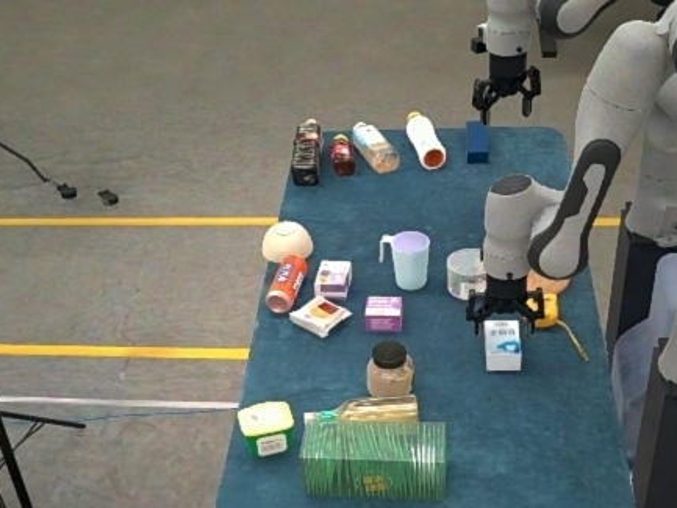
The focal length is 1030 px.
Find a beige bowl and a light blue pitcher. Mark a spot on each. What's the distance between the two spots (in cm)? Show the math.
Beige bowl: pixel (285, 235), depth ≈ 231.5 cm
Light blue pitcher: pixel (416, 246), depth ≈ 221.3 cm
Offset across the image ≈ 28.6 cm
Depth offset = 231.5 - 221.3 = 10.2 cm
Total distance = √(offset across the image² + depth offset²) = √(28.6² + 10.2²) = 30.4 cm
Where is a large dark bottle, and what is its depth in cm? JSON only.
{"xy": [304, 174], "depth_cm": 254.3}
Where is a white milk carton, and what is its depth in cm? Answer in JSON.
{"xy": [496, 339], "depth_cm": 200.0}
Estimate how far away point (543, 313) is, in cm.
194.4
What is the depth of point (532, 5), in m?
2.02
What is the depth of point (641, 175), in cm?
223.2
